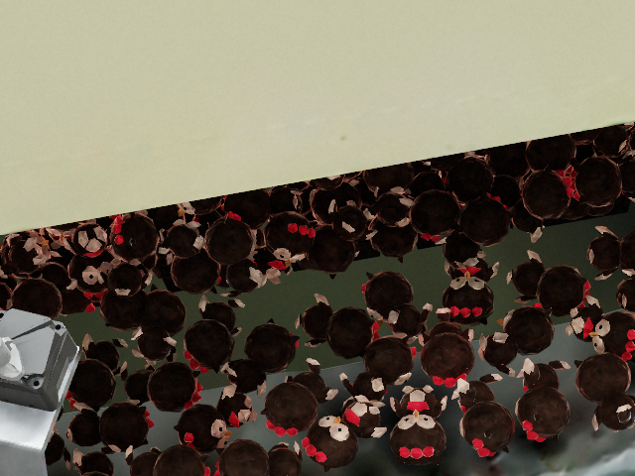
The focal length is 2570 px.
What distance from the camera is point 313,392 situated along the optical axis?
1129mm

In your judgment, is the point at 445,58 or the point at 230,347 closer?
the point at 445,58

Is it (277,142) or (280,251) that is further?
(280,251)

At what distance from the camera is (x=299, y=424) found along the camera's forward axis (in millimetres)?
1115

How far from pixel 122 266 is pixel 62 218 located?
0.676ft

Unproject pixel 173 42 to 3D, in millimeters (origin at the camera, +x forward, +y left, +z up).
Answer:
(900, 51, 69)

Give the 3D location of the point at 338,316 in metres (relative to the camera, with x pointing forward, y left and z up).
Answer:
(1.148, -0.010, -0.035)

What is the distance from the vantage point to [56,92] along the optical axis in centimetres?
90.9

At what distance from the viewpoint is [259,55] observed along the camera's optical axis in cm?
90.9

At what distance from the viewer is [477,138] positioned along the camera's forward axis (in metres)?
0.953

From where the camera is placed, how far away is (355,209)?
116.6 centimetres

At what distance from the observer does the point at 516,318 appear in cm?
113.6

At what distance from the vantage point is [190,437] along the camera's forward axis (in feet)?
3.656

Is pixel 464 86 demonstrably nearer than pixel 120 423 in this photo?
Yes

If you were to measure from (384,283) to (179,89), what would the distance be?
266mm

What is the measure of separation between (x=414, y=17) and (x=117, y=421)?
0.963 ft

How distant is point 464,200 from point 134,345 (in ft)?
0.546
